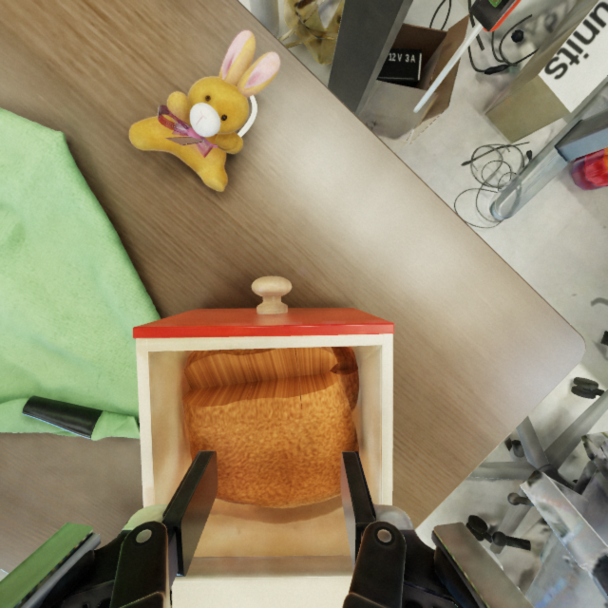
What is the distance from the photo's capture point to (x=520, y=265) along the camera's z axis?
931 millimetres

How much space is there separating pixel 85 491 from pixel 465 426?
0.310 metres

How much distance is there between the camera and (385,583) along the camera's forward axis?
0.072 m

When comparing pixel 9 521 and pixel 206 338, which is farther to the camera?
pixel 9 521

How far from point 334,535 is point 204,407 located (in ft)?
0.337

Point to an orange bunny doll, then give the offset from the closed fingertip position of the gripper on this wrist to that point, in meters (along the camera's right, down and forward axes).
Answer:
(211,128), offset (-0.038, -0.168, 0.021)

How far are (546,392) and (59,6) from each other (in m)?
0.437

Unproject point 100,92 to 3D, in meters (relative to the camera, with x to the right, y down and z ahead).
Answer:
(-0.132, -0.137, 0.187)

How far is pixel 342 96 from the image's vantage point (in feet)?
1.997

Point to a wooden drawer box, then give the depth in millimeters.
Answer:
[155,381], 131 millimeters

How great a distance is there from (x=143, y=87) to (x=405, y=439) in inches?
12.45

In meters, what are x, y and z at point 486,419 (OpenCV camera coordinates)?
(0.150, 0.095, 0.237)

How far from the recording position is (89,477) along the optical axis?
228 mm

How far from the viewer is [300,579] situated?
0.400 feet

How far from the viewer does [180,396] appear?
160mm

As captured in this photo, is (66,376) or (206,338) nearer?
(206,338)

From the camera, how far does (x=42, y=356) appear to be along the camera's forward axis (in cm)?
20.9

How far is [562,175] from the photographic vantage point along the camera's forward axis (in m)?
0.892

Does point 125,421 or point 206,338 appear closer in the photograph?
point 206,338
